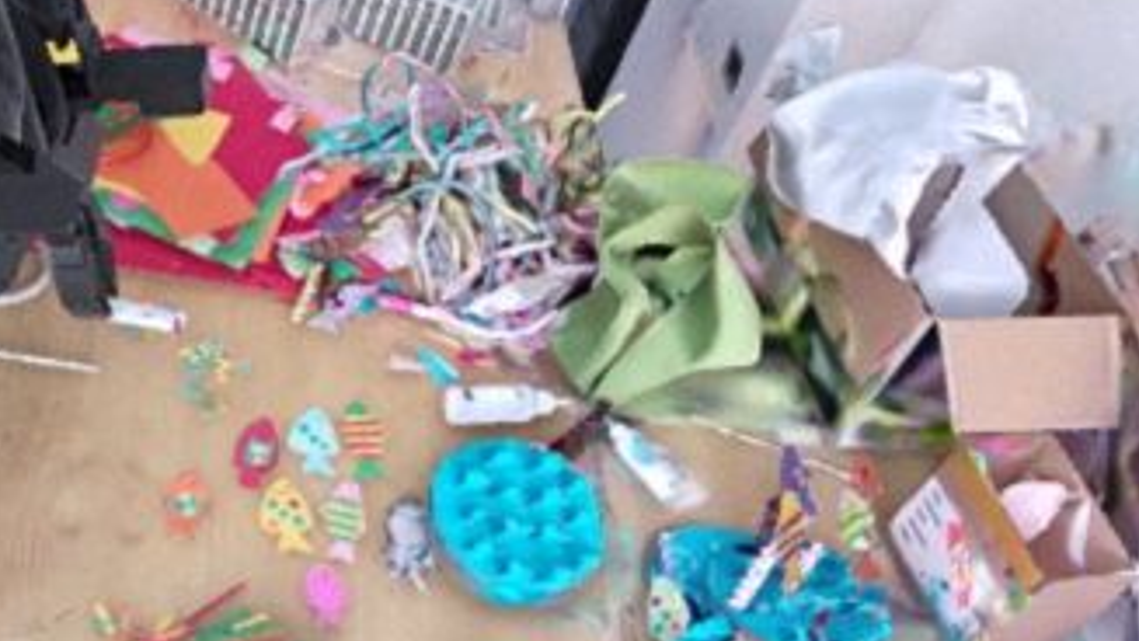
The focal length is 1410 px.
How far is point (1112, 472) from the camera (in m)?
1.239
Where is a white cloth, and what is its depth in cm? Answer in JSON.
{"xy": [876, 123], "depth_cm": 124.8}
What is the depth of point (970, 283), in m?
1.250
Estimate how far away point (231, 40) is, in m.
1.506
